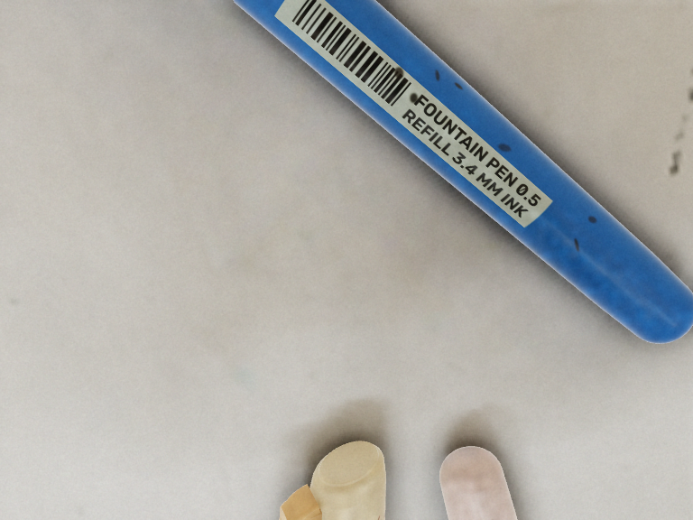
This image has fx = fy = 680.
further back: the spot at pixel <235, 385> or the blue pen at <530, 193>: The spot at pixel <235, 385>
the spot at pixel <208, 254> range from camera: 10.8 cm
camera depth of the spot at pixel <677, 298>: 9.8 cm
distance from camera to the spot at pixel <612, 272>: 9.6 cm
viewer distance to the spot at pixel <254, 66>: 10.0 cm
